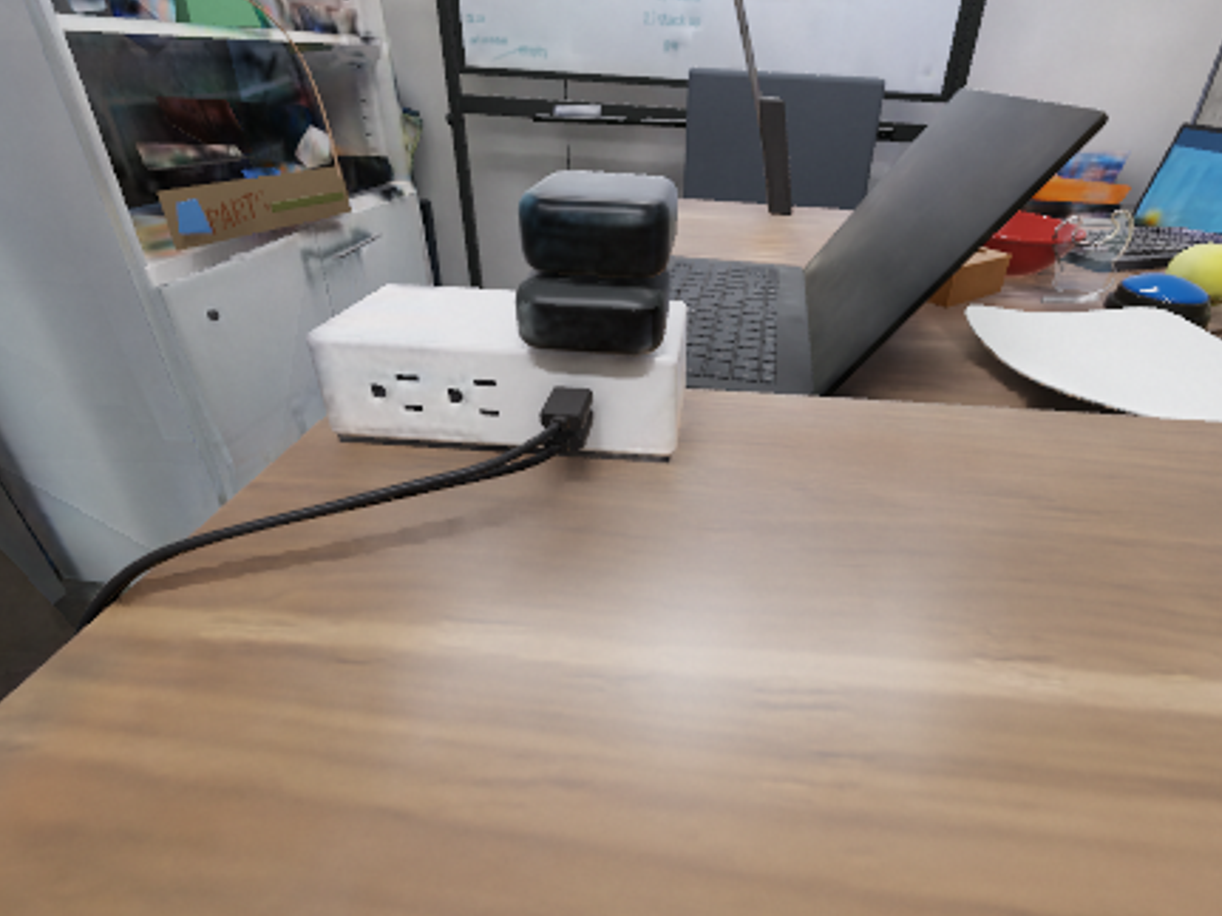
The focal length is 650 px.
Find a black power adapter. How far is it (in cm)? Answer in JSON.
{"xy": [625, 239], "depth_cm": 21.8}
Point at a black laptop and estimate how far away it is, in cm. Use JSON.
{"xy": [871, 279], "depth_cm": 47.3}
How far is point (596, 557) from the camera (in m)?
0.216
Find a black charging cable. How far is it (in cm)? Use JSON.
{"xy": [387, 494], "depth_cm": 19.5}
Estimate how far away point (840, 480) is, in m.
0.263
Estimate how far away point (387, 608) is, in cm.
19.2
